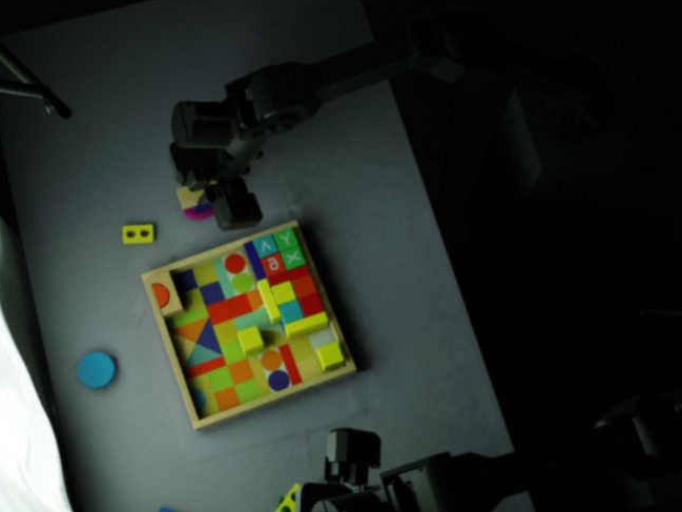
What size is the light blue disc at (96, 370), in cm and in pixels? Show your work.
Real size ~ 5.3 cm
Endpoints: (96, 352), (96, 390)
Size in pixels = 390 - 352 = 38 px
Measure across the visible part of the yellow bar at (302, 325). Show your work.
Real size ~ 6.1 cm
Endpoints: (286, 331), (327, 318)
Size in pixels = sqrt((327 - 286)**2 + (331 - 318)**2) = 43 px
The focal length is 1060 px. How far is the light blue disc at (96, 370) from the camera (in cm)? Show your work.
Depth = focal length * real size / size in pixels = 1060 * 5.3 / 38 = 147.8 cm
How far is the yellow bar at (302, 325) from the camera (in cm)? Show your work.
Depth = focal length * real size / size in pixels = 1060 * 6.1 / 43 = 150.4 cm
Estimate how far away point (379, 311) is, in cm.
151.4
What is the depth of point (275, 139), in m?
1.599
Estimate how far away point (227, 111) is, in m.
1.310
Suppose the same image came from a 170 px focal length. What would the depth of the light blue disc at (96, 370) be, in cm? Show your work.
Depth = focal length * real size / size in pixels = 170 * 5.3 / 38 = 23.7 cm
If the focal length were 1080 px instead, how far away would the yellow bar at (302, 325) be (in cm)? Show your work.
Depth = focal length * real size / size in pixels = 1080 * 6.1 / 43 = 153.2 cm
